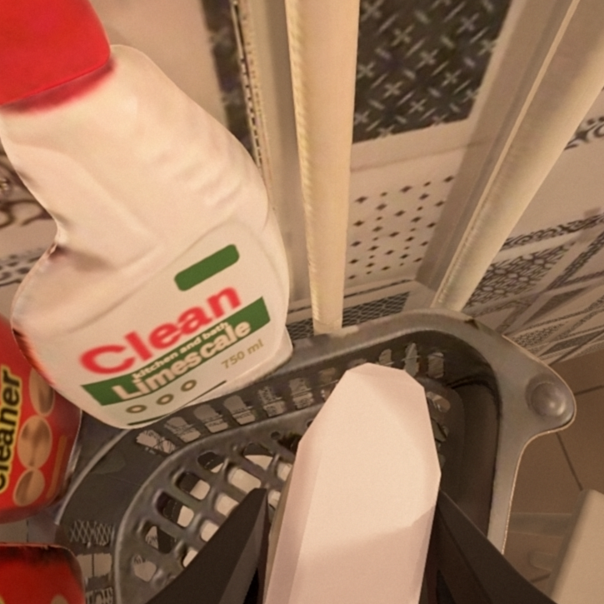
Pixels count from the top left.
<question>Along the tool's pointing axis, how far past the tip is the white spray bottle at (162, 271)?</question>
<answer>6.9 cm</answer>
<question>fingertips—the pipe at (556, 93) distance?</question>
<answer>16.7 cm</answer>
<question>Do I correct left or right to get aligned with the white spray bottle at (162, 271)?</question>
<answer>left</answer>
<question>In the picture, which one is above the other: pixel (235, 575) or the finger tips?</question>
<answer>the finger tips</answer>
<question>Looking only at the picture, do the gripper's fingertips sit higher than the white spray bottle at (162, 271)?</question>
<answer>no</answer>
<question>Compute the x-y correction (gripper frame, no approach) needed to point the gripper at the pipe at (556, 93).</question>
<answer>7.9 cm to the right, 7.6 cm up</answer>
